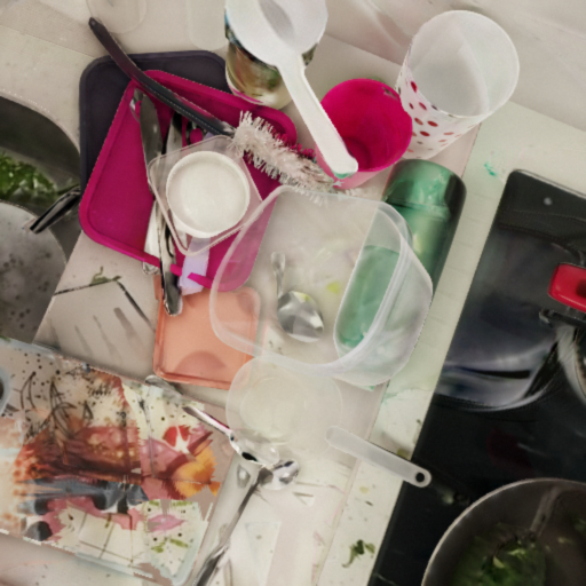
What width must the gripper clear to close on the white round container near (220, 182)?
(1) 10.3 centimetres (2) 4.7 centimetres (3) 6.9 centimetres

(3)

What's the distance from my viewpoint to the dotted cup near (430, 87)?
(1) 78.6 centimetres (2) 50.8 centimetres

(1)

For this image, determine the depth of the magenta rectangular tray near (117, 174).
(1) 108.4 centimetres (2) 75.1 centimetres

(2)

distance from the bottle brush near (277, 161) to the clear plastic tub near (331, 229)?
(1) 2.7 centimetres (2) 7.9 centimetres (3) 1.6 centimetres (4) 4.6 centimetres

(2)

